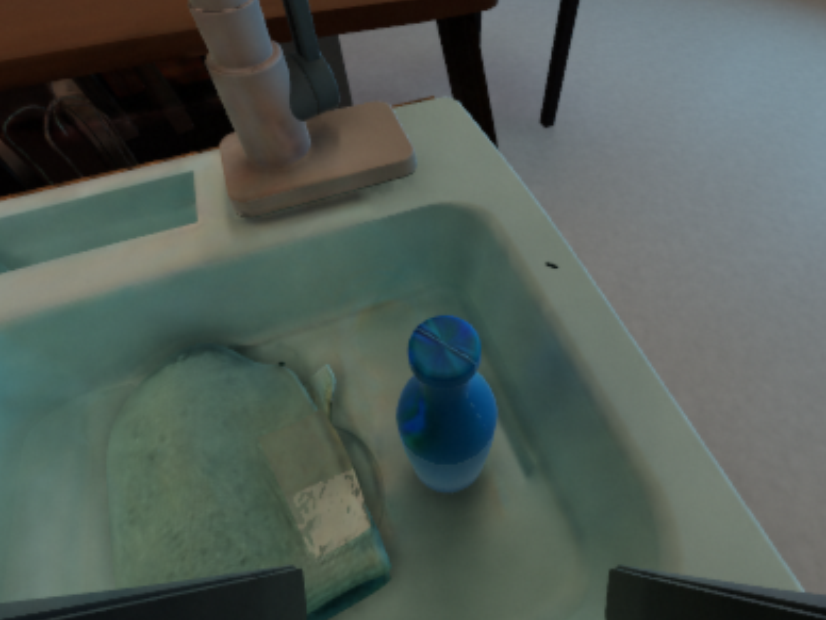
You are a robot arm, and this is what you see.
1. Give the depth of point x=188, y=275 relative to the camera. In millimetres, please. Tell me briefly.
Somewhere near 174 mm.
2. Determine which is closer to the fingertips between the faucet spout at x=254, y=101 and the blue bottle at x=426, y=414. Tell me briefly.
The closer one is the blue bottle.
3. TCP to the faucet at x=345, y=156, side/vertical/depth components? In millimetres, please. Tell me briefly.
The faucet at x=345, y=156 is 50 mm left, 82 mm up and 138 mm forward.
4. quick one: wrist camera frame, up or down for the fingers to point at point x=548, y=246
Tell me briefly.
Up, in its own frame.
